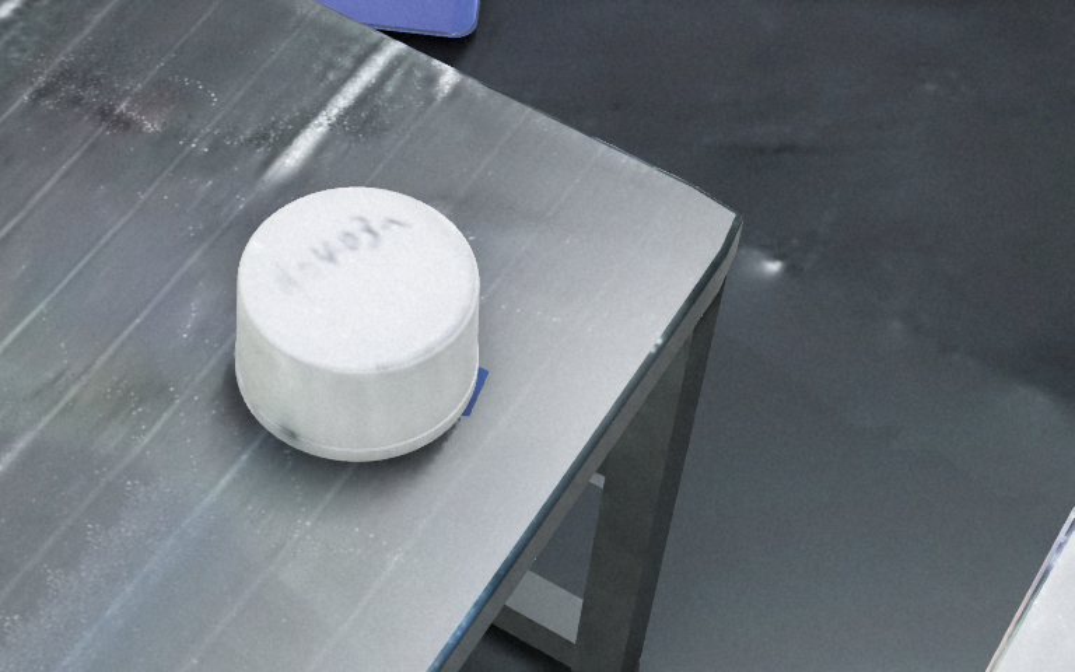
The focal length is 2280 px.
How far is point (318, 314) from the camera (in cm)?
36.0
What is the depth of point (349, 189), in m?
0.376
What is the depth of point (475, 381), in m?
0.380
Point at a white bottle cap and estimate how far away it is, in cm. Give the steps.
Pixel: (388, 297)
Edges: (355, 461), (359, 187)
Span in the image = √((359 − 355)² + (461 − 187)²) = 274 px
Physical span ≈ 4.5 cm
Distance = focal length × physical span ÷ span in the image = 2280 × 4.5 ÷ 274 = 37.4 cm
